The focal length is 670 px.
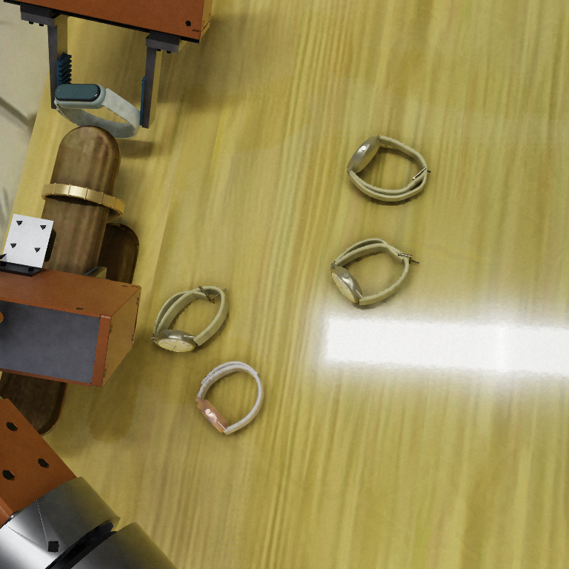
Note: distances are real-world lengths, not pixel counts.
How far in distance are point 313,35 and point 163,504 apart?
16.70 inches

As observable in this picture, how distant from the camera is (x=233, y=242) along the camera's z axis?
576 mm

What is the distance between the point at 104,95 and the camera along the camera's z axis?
536 millimetres

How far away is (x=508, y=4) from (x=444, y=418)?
347 millimetres

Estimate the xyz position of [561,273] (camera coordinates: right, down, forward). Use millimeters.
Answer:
(206, -9, 498)

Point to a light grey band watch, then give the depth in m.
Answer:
(81, 95), 0.536 m

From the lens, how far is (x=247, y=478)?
52.4 centimetres

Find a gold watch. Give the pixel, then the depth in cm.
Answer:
[70, 191], 53.2 cm

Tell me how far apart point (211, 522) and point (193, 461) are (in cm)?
4.9

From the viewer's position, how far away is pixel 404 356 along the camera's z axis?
514 millimetres

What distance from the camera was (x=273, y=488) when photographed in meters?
0.517

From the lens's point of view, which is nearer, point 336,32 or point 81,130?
point 81,130

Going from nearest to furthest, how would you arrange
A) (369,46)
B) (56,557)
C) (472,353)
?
(56,557) < (472,353) < (369,46)

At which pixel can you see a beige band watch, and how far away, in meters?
(367, 147), 0.528 meters

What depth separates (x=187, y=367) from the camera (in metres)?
0.559

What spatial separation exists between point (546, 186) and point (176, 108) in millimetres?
333

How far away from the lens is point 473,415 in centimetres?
49.1

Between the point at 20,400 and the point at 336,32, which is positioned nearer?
the point at 20,400

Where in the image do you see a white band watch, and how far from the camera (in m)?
[209, 413], 0.512 m

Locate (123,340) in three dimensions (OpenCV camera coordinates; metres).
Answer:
(-0.103, 0.036, 0.428)

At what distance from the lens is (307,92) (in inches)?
23.31
